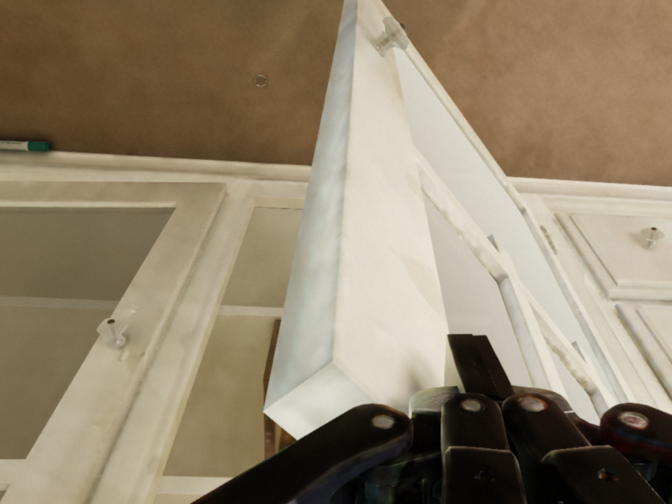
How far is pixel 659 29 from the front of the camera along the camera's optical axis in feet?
3.340

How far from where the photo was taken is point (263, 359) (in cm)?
85.5

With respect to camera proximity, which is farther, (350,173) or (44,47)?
(44,47)

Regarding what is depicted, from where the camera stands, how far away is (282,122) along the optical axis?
1.120 metres

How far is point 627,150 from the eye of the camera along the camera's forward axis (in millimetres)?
1117

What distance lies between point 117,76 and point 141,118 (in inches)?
3.08

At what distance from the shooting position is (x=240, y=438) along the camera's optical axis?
93.0 cm

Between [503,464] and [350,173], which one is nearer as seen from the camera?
[503,464]

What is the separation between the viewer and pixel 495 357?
0.149 metres

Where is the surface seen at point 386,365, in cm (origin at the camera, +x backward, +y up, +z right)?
(-15.9, -2.9, 1.3)

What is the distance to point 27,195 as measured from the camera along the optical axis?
1032 mm

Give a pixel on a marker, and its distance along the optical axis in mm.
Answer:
(34,147), 1142 mm

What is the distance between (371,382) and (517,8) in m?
1.012

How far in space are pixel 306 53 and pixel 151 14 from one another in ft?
0.837

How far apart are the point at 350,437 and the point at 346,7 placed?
0.621 m

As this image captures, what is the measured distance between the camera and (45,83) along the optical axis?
3.629 ft

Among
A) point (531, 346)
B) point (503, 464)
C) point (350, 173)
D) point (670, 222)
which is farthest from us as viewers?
point (670, 222)

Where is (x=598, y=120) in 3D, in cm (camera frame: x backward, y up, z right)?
(-109.4, 23.7, 47.4)
